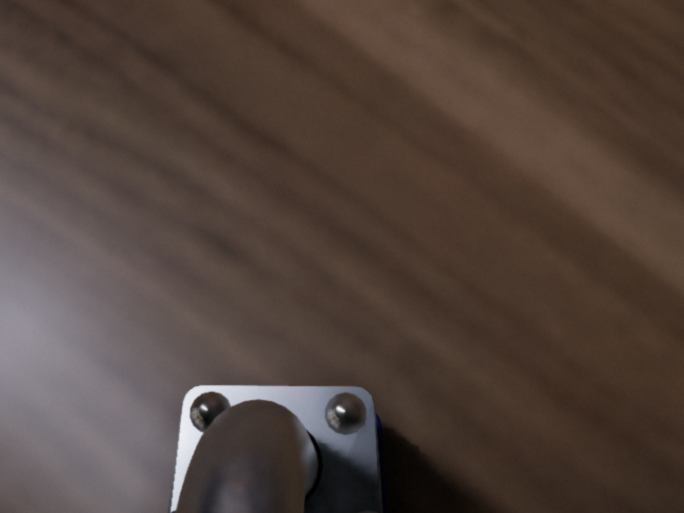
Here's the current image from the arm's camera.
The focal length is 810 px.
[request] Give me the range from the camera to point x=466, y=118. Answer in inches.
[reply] Roughly 5.6in.
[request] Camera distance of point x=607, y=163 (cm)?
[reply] Roughly 13.9cm.
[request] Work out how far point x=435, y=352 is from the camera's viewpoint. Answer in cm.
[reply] Roughly 12.9cm.
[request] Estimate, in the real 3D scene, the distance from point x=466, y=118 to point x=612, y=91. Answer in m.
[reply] Roughly 0.027m.
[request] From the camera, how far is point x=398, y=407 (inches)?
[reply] Roughly 5.0in.
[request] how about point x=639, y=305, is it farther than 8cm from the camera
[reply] Yes.
